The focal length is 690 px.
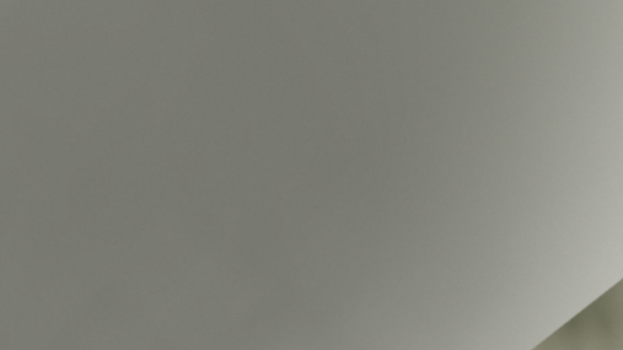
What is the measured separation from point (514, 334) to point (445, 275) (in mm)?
689

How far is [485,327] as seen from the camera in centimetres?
276.8

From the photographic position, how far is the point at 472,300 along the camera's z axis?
262.8cm

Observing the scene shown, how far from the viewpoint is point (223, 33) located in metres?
1.503

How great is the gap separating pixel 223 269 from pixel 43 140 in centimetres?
61.9

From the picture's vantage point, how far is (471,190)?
2.367 meters

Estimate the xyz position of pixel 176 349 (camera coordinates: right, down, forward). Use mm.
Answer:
(-348, 448, 1738)

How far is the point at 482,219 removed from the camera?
2473mm

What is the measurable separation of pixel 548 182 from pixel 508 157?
0.329 meters

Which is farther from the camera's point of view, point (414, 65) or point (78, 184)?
point (414, 65)

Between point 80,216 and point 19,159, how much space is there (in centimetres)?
19.7

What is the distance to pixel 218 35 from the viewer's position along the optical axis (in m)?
1.496

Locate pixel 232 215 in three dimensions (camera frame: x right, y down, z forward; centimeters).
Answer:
(-19.8, 10.2, 170.7)

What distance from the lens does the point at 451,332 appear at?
2612 millimetres

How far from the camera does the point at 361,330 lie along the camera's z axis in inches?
88.25

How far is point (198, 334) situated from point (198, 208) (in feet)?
1.205

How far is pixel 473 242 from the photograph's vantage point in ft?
8.173

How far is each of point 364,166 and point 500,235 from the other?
85.1cm

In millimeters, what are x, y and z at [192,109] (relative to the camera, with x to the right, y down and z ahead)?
(-268, -146, 1518)
